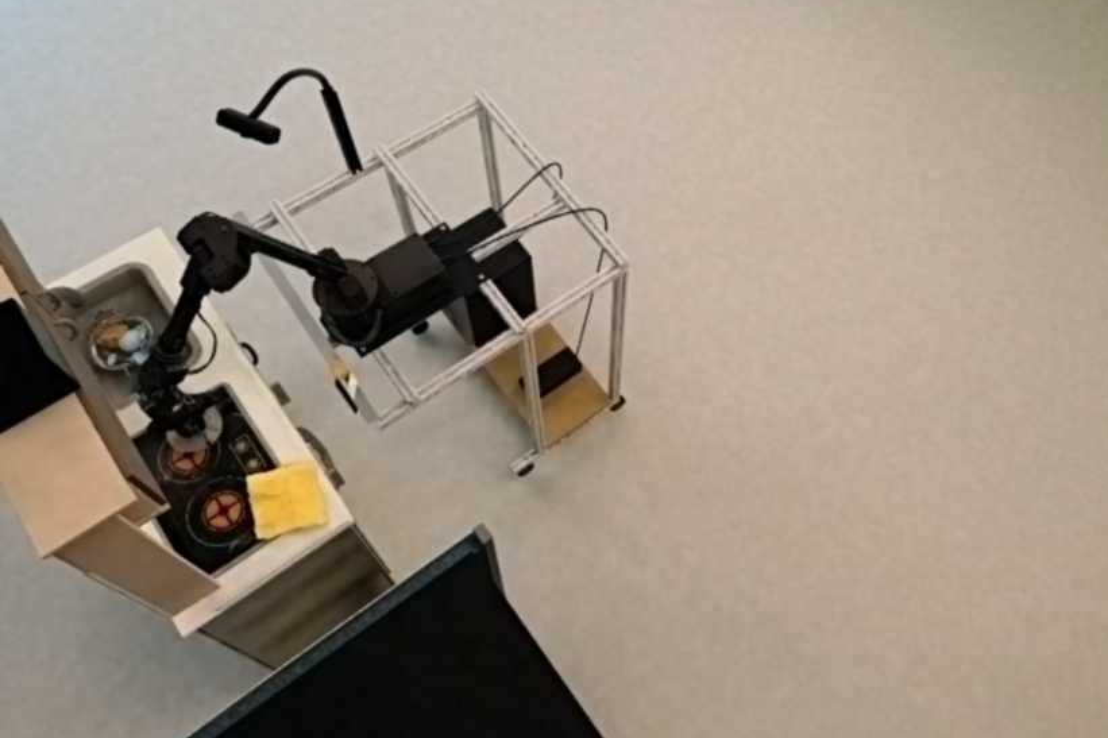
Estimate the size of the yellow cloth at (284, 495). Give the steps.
True span ~ 10.1 cm
Edge pixels: (278, 468), (292, 529)
Apparent span = sqrt((292 - 278)**2 + (529 - 468)**2) = 63 px
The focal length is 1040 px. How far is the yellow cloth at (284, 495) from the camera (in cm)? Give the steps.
Depth = focal length * true span / apparent span = 1040 * 10.1 / 63 = 166.7 cm
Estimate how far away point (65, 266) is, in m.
2.522
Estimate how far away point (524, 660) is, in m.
1.344
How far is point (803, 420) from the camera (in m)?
2.494
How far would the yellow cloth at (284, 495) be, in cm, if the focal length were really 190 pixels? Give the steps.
Depth = focal length * true span / apparent span = 190 * 10.1 / 63 = 30.5 cm
